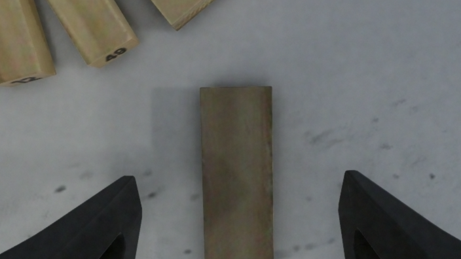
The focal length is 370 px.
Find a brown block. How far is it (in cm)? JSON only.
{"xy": [234, 161], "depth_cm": 11.6}
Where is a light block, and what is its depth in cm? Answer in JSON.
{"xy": [96, 46], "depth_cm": 11.5}
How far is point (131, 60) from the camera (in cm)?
12.5
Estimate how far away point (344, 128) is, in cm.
12.8
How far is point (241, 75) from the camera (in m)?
0.126
